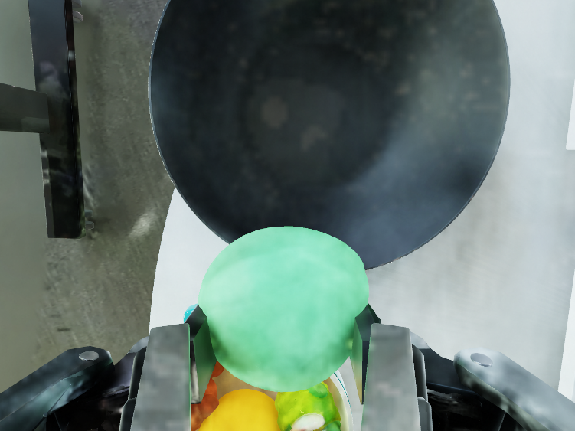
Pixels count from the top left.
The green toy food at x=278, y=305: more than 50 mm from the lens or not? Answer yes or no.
Yes.
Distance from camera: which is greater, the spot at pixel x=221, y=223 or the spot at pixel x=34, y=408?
The spot at pixel x=221, y=223.
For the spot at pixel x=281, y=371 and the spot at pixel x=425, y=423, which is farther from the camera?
The spot at pixel x=281, y=371.
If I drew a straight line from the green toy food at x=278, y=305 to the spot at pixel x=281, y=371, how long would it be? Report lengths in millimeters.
22 mm.
